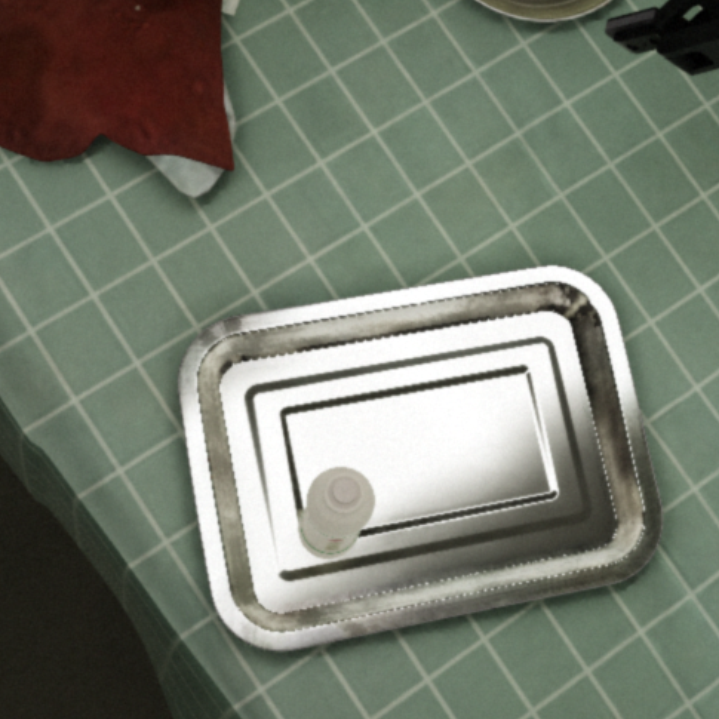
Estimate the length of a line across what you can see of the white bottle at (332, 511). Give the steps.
Real size: about 3.3 cm
Edge pixels: (305, 498), (363, 527)
Size in the image = sqrt((363 - 305)^2 + (527 - 498)^2) = 65 px
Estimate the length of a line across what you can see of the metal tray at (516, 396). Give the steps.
Real size: about 25.7 cm
Edge pixels: (194, 497), (638, 405)
Size in the image = sqrt((638 - 194)^2 + (497 - 405)^2) = 453 px
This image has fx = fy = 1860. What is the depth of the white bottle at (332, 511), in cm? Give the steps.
Depth = focal length * real size / size in the image = 1860 * 3.3 / 65 = 94.4 cm
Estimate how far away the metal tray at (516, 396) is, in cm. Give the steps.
Depth = focal length * real size / size in the image = 1860 * 25.7 / 453 = 105.5 cm
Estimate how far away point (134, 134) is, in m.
1.07
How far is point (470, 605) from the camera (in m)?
1.02
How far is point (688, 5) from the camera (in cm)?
94.3
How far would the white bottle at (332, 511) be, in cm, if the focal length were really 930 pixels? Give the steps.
Depth = focal length * real size / size in the image = 930 * 3.3 / 65 = 47.2 cm
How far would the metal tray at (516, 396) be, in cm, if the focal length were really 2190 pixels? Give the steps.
Depth = focal length * real size / size in the image = 2190 * 25.7 / 453 = 124.2 cm
